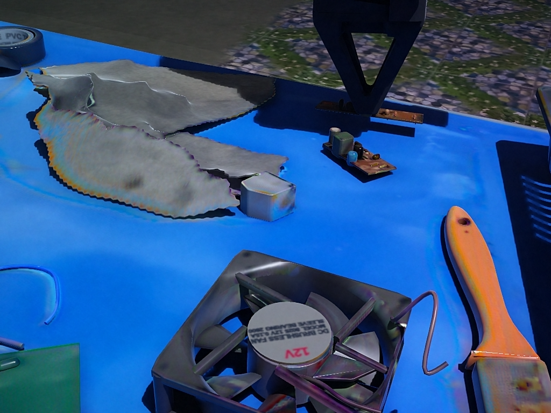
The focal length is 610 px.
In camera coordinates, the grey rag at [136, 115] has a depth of 397 mm.
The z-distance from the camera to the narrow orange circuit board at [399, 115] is 424 mm.
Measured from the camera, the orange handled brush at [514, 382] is 235 mm away.
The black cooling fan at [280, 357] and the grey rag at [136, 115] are 229 mm apart.
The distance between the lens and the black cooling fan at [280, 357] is 221 mm.
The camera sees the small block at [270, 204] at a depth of 328 mm.
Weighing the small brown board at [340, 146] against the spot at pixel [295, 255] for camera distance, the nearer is the spot at pixel [295, 255].
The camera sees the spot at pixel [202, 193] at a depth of 334 mm.
